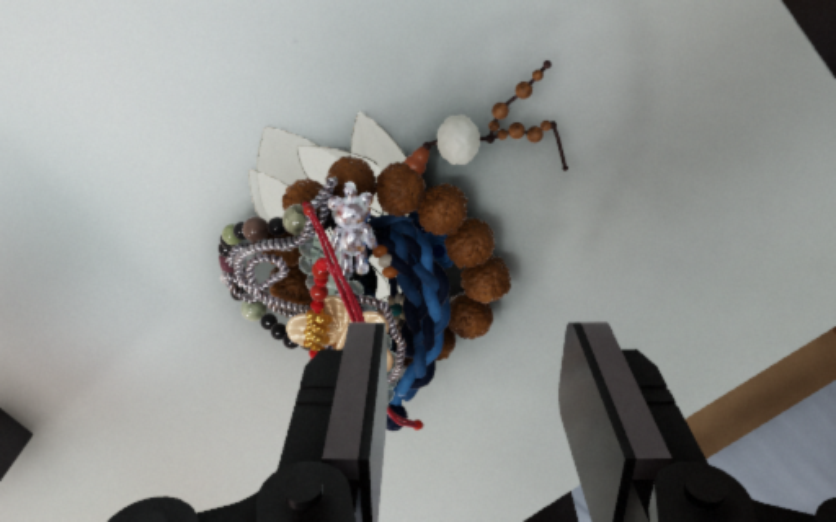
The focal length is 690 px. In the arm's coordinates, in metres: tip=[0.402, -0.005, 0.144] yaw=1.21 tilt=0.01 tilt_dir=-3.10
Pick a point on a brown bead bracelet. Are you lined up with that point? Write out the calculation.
Brown bead bracelet: pixel (431, 206)
Going straight down, the gripper lands at: (450, 151)
Error right in the image ≈ -0.007 m
Error up in the image ≈ -0.021 m
Image right, in the arm's axes = (cos(yaw), sin(yaw)) = (cos(1.21), sin(1.21)) = (0.353, 0.936)
Image up, in the arm's axes = (-sin(yaw), cos(yaw)) = (-0.936, 0.353)
Move = error right * image right + error up * image up = -0.007 * (0.353, 0.936) + (-0.021) * (-0.936, 0.353) = (0.017, -0.014) m
Goal = tip + move = (0.402, -0.005) + (0.017, -0.014) = (0.419, -0.019) m
Length of the move = sqrt(0.017^2 + (-0.014)^2) = 0.022 m
Lined up (within 0.02 m)? 0.022 >= 0.02, so no
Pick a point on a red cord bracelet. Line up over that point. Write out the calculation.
Red cord bracelet: pixel (355, 312)
Going straight down, the gripper lands at: (450, 151)
Error right in the image ≈ -0.031 m
Error up in the image ≈ -0.035 m
Image right, in the arm's axes = (cos(yaw), sin(yaw)) = (cos(1.21), sin(1.21)) = (0.353, 0.936)
Image up, in the arm's axes = (-sin(yaw), cos(yaw)) = (-0.936, 0.353)
Move = error right * image right + error up * image up = -0.031 * (0.353, 0.936) + (-0.035) * (-0.936, 0.353) = (0.022, -0.041) m
Goal = tip + move = (0.402, -0.005) + (0.022, -0.041) = (0.424, -0.046) m
Length of the move = sqrt(0.022^2 + (-0.041)^2) = 0.047 m
Lined up before moving (within 0.02 m)? 0.047 >= 0.02, so no
